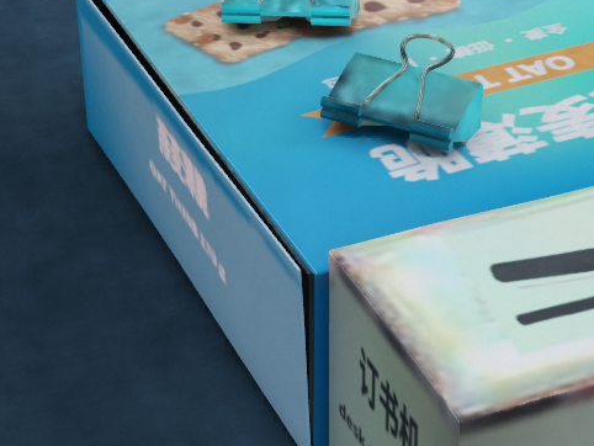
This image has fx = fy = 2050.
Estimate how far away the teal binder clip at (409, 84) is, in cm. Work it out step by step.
Actual size ~ 3.3 cm
Endpoints: (345, 67), (481, 103)
Size in the image = sqrt((481 - 345)**2 + (103 - 67)**2) = 141 px
Depth = focal length * actual size / size in the image = 2050 * 3.3 / 141 = 48.0 cm
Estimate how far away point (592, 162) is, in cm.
45.1
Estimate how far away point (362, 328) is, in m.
0.40
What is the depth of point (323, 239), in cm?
42.5
